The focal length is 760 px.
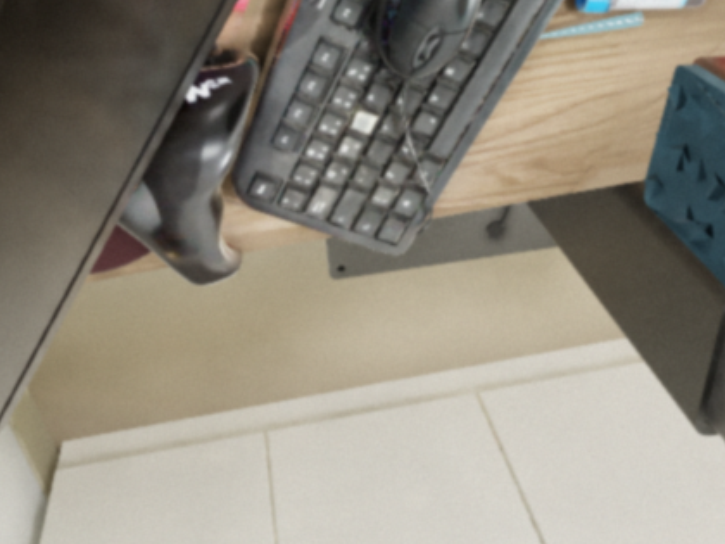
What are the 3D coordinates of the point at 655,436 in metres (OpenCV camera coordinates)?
(0.546, 0.307, 1.489)

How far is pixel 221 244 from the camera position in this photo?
51.6 cm

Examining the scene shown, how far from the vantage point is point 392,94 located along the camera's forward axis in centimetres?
48.0

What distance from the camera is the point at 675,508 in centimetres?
135.6

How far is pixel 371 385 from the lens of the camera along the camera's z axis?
1.692 meters

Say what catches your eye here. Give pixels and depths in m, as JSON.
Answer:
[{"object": "black mouse", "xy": [442, 2], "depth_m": 0.417}]

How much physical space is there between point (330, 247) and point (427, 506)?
549 mm

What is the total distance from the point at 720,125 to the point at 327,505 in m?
1.411

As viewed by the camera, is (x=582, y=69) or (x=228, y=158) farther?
(x=582, y=69)

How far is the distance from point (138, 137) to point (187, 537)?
1.179 metres

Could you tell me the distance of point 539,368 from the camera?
1690 millimetres

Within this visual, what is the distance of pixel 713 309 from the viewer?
550mm

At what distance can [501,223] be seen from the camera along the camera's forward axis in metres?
1.176

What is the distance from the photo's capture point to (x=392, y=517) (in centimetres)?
138.5

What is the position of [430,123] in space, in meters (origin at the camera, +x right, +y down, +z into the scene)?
(0.044, -0.096, 0.495)

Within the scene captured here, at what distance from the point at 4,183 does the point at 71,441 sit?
1.561 m

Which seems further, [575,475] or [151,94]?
[575,475]

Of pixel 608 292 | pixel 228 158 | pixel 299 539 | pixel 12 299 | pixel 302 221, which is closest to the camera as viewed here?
pixel 12 299
